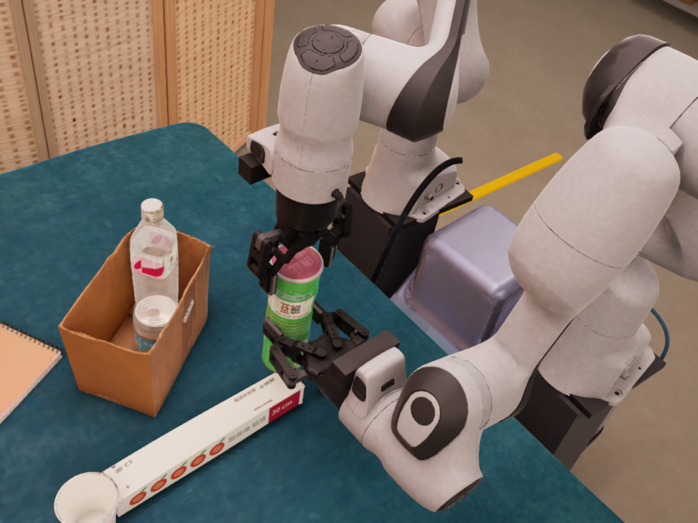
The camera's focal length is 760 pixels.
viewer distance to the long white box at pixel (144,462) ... 1015 mm.
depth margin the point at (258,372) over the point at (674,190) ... 506 mm.
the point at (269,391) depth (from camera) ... 1123 mm.
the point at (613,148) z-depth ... 684 mm.
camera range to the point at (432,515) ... 1065 mm.
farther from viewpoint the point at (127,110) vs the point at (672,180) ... The point at (127,110).
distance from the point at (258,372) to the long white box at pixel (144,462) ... 243 mm.
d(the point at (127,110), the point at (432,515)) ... 1482 mm.
